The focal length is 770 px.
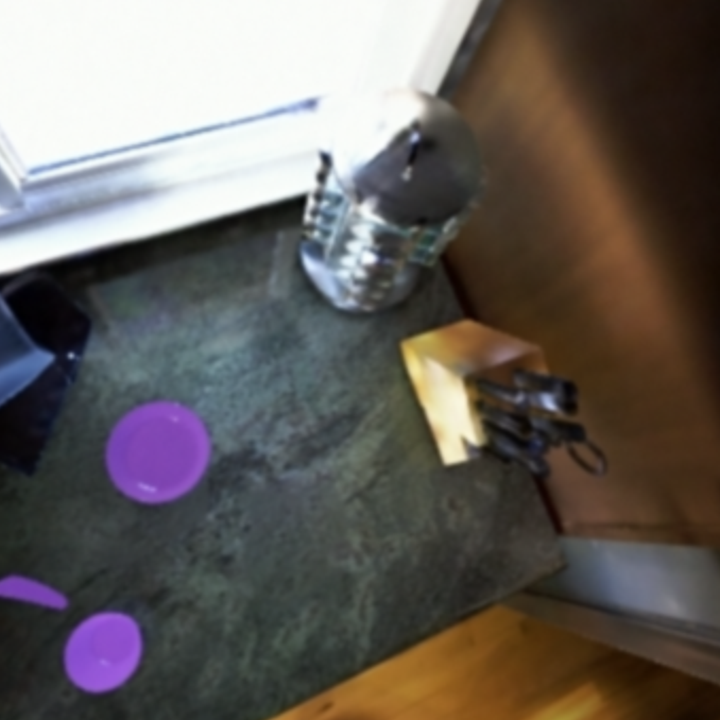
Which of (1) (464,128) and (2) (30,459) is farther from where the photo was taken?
(2) (30,459)

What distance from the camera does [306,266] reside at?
3.557 feet

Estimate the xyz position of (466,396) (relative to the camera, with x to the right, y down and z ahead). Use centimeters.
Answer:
(12.3, 4.0, 88.5)

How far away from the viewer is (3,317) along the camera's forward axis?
812mm

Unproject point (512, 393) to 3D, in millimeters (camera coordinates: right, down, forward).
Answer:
(160, 34, 795)

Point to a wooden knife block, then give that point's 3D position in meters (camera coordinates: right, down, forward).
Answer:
[457, 366], at (0.118, 0.006, 0.916)

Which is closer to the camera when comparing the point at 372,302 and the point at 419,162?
the point at 419,162

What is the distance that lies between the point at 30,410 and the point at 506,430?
0.59 metres

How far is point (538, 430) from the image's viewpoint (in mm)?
908

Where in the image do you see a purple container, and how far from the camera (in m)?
(139,444), 1.026 m

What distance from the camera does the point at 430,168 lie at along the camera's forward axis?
0.79m

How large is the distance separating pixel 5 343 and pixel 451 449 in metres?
0.54

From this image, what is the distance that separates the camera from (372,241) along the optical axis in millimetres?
805

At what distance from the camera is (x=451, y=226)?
93.4 cm

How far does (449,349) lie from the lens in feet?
3.25

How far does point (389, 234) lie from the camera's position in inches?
31.37

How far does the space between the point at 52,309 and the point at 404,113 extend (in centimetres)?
52.5

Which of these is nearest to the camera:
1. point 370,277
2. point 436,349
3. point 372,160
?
point 372,160

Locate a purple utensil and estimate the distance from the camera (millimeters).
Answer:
[32, 593], 980 millimeters

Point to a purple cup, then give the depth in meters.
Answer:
[98, 650], 0.979 meters

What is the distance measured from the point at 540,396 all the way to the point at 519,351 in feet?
0.30
